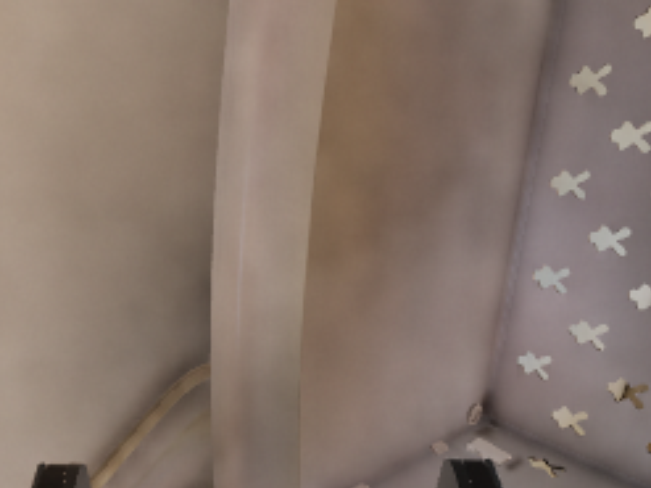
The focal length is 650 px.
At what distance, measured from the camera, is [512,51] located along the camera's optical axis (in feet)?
1.122

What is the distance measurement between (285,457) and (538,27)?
293mm

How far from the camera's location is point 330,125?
25.1cm

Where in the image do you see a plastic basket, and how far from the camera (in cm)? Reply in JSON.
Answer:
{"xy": [341, 11], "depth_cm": 24.4}

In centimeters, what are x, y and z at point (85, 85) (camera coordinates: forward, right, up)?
(19.0, -7.1, 4.5)

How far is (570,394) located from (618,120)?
0.146 m

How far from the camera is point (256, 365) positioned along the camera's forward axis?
0.399ft

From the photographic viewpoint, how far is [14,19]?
0.562ft

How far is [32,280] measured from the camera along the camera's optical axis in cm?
18.5

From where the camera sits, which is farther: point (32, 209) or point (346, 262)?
point (346, 262)

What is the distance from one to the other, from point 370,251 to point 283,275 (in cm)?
16.6

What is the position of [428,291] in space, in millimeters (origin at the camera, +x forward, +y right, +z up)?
(328, 49, -26)

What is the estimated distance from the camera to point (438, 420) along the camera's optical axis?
1.195 ft

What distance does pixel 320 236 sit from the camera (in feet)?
0.846

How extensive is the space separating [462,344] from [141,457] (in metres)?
0.201

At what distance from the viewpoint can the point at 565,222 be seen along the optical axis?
36.9 cm
